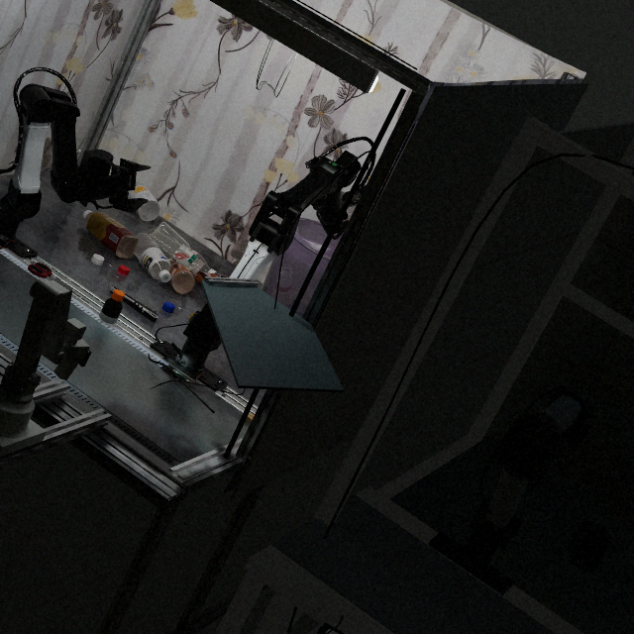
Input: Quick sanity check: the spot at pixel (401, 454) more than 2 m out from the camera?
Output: yes
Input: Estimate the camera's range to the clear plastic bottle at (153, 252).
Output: 4.15 m
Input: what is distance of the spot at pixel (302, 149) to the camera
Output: 4.43 m
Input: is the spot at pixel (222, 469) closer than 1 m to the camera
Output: no
